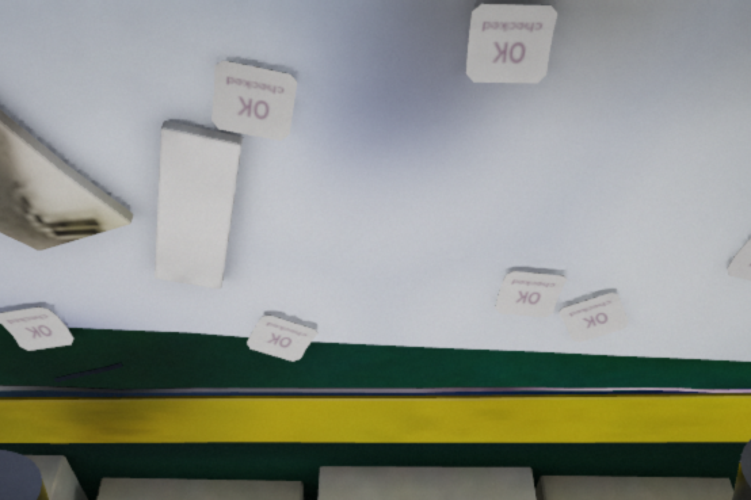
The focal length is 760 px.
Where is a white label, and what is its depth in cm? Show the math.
Position in the image: (500, 35)
Edge pixels: (467, 42), (551, 44)
Apparent span = √((551 - 467)² + (44 - 42)²) = 84 px
Actual span ≈ 2.1 cm
Depth = focal length × actual span / apparent span = 760 × 2.1 / 84 = 19.0 cm
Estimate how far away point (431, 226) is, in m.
0.236
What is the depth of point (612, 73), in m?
0.198
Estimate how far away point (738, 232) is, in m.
0.241
